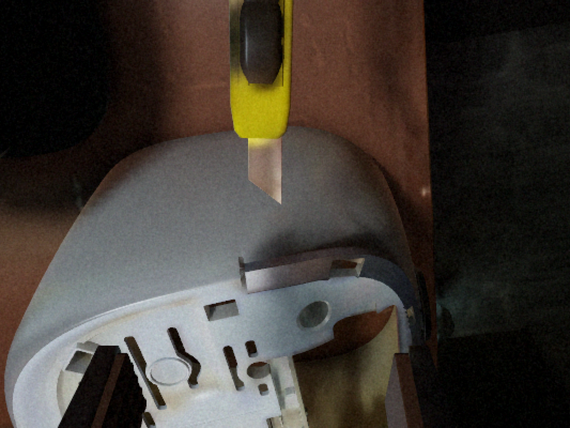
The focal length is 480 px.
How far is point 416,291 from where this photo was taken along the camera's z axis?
0.877 feet

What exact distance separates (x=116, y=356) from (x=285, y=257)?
0.332 ft

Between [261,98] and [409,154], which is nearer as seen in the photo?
[261,98]

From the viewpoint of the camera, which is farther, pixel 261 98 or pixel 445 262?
pixel 445 262

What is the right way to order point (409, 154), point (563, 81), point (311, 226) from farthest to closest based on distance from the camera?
1. point (563, 81)
2. point (409, 154)
3. point (311, 226)

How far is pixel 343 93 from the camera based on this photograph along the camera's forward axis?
284mm

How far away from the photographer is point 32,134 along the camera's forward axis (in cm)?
28.5

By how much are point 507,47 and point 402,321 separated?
2.793 ft

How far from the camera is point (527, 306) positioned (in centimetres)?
125.6

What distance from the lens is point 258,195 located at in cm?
22.8

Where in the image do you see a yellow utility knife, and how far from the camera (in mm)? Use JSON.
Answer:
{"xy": [255, 36], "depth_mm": 114}

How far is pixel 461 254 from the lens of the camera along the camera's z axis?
117.4cm

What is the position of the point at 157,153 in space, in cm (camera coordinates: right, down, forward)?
(-7.5, -3.6, 28.8)

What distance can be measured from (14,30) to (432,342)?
0.36 meters

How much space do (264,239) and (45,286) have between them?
0.326 feet

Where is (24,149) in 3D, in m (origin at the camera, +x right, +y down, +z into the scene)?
(-0.154, -0.038, 0.290)

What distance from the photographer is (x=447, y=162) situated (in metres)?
1.04

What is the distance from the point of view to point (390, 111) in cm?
28.9
